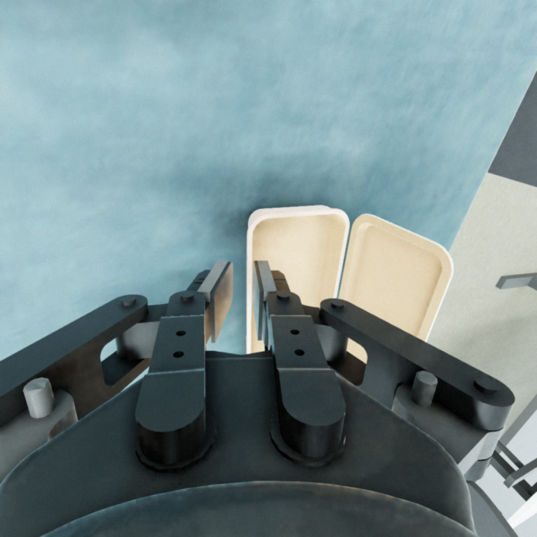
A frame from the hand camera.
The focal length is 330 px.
From the hand's current position, the spot at 354,49 is to the right.
I need to move sideways to line up with the spot at 217,251, and the move is 1.1 centimeters to the left.
The lateral and vertical move bringing the gripper in line with the spot at 307,108 is 3.3 centimeters to the right and 7.7 centimeters up.
The depth of the spot at 354,49 is 14.2 centimeters.
